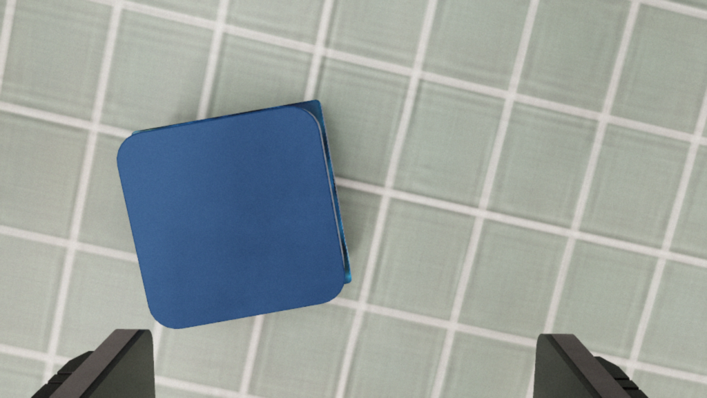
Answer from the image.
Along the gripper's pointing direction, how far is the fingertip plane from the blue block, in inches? 1.9 in
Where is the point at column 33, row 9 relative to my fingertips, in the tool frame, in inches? 4.6 in to the left; 3.6 in up; 4.3 in forward
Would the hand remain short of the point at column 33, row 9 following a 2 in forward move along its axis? Yes
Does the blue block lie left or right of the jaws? Left
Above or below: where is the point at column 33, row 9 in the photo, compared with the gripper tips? Above
